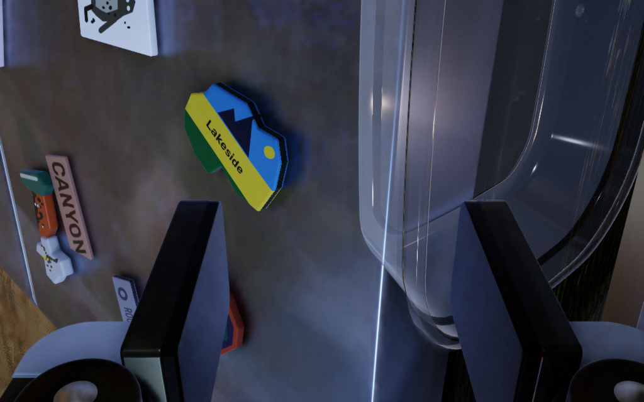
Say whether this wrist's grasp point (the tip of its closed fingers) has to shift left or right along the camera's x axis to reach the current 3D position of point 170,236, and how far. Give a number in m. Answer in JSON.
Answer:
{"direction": "left", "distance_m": 0.024}

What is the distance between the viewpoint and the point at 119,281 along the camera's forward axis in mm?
484

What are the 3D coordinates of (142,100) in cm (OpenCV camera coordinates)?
(-10.6, -6.0, 38.3)

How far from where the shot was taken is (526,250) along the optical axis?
87 mm

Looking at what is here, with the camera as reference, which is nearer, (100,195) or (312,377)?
(312,377)

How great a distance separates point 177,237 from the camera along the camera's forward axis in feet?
0.295

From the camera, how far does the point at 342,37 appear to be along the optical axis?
0.249m

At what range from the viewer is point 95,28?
0.388 metres

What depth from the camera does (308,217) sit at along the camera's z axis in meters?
0.298

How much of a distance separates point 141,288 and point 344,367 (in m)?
0.214

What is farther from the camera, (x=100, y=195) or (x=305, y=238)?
(x=100, y=195)

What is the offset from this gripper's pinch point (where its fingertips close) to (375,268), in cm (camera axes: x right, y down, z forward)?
(2.0, 2.1, 16.5)

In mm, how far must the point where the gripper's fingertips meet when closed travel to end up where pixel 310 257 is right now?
198

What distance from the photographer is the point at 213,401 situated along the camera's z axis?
17.21 inches

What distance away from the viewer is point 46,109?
1.650ft

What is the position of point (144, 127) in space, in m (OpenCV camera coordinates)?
(-0.108, -0.044, 0.392)

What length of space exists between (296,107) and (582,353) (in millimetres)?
222

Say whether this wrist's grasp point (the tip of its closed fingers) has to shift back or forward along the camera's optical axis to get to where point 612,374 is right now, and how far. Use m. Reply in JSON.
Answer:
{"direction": "back", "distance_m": 0.045}

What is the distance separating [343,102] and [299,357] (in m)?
0.147

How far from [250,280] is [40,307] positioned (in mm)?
439

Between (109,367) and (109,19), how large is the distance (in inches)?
13.62

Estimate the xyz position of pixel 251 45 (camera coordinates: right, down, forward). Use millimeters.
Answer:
(-32, -70, 292)

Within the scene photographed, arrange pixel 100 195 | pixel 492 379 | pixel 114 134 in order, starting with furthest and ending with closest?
pixel 100 195
pixel 114 134
pixel 492 379

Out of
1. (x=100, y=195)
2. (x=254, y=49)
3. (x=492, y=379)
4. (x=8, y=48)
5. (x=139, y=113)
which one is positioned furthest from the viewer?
(x=8, y=48)

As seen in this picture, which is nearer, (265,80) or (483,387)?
(483,387)

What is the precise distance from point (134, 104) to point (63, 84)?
0.341ft

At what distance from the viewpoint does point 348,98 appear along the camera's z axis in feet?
0.840
